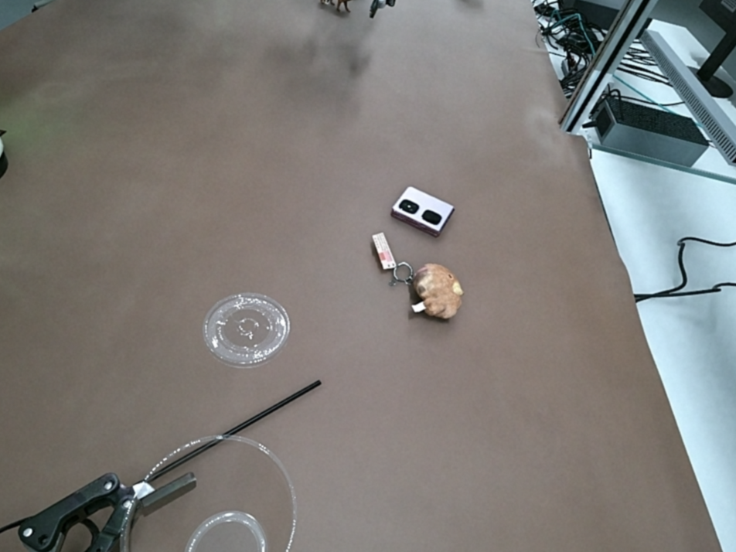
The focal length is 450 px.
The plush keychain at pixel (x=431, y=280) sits 58.7 cm from the camera.
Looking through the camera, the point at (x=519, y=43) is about 134.7 cm away.
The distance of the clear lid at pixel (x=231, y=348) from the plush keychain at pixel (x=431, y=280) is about 26.4 cm.
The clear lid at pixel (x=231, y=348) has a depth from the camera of 50.9 cm.
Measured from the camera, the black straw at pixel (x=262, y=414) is 46.8 cm away.
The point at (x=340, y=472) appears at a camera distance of 45.1 cm.
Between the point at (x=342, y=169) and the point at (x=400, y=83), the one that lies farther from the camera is the point at (x=400, y=83).
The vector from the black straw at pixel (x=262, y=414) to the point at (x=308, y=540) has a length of 12.8 cm.
